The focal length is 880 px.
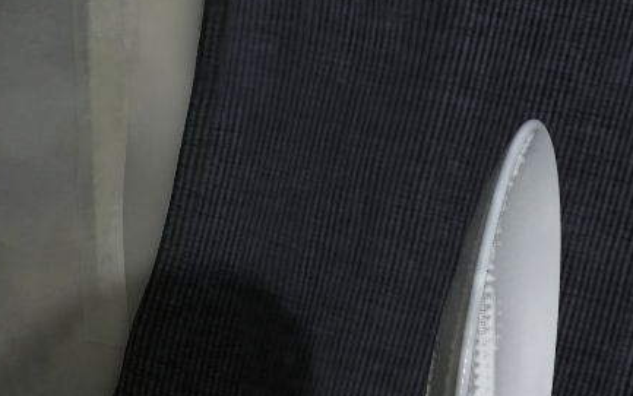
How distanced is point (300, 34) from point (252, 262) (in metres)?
0.10

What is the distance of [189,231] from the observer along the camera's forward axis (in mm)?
403

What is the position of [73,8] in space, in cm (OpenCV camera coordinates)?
(-11.4, -8.9, 40.7)

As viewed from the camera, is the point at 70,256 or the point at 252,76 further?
the point at 70,256

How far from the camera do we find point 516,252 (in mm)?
244

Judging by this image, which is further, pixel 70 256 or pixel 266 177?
pixel 70 256

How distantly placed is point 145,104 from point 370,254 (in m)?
0.12

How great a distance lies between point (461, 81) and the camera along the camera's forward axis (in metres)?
0.37

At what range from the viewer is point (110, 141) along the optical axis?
1.344 feet

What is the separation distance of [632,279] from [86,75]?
0.26 metres

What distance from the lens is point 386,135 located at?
379mm

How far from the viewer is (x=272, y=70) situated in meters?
0.39

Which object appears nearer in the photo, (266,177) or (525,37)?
(525,37)

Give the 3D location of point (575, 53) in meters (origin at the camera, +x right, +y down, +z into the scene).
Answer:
(0.103, -0.058, 0.361)

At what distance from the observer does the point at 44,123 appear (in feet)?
1.36

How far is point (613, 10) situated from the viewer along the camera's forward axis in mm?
355

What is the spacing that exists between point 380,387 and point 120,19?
20.5 centimetres
